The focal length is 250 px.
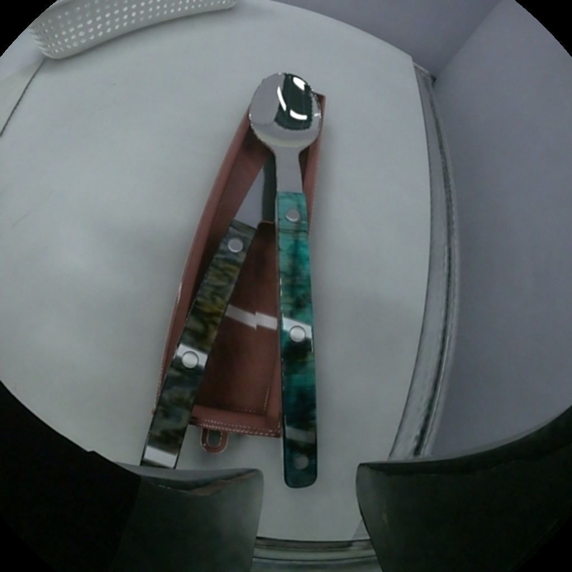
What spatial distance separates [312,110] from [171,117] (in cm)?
9.6

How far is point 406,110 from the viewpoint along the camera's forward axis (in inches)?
8.38

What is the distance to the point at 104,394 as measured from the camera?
3.43 inches

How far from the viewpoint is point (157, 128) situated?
0.425ft

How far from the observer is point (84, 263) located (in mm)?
99

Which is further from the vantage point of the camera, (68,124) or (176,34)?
(176,34)

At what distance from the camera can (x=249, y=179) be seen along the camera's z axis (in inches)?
5.16

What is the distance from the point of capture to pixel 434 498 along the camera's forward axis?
0.027 m

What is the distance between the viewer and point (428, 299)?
0.521ft

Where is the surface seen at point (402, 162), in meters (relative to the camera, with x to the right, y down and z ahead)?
(0.096, -0.101, 0.176)

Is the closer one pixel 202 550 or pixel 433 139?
pixel 202 550

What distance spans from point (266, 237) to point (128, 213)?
76 millimetres

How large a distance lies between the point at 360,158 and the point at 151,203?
142mm

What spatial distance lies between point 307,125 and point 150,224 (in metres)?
0.105

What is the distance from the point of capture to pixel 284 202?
99 millimetres

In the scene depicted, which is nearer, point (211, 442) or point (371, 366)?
point (211, 442)

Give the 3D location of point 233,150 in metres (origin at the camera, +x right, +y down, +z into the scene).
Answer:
(-0.027, -0.071, 0.118)
